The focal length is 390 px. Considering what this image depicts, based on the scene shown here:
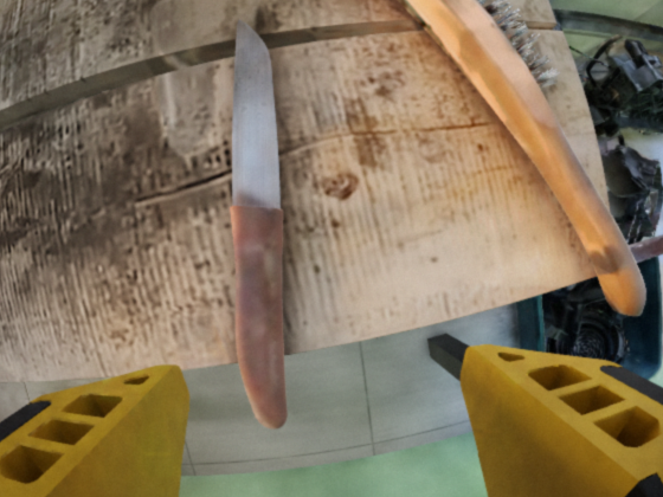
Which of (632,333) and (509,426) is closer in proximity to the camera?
(509,426)

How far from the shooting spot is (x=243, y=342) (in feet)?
0.508

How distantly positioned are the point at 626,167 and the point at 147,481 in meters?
0.955

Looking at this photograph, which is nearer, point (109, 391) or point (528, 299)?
point (109, 391)

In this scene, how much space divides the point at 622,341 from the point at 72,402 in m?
0.968

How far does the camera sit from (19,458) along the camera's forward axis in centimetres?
4.5

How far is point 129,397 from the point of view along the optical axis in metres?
0.070

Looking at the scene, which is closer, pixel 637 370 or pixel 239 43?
pixel 239 43

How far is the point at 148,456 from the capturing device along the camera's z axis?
68 millimetres

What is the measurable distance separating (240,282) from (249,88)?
81 millimetres

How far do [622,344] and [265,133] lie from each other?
0.911 meters

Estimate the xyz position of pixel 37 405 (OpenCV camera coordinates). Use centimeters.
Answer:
(-6.1, 3.3, 6.1)

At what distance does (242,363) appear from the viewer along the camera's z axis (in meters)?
0.156

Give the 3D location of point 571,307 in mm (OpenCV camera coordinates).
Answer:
(477, 118, 671)

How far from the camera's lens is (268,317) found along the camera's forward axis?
0.155 meters

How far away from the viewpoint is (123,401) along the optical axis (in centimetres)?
6.8

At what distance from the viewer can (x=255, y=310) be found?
15.4cm

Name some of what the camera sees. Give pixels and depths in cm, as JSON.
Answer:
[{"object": "wooden wire brush", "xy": [514, 104], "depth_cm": 14.7}, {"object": "brown handled knife", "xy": [266, 327], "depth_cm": 15.5}]
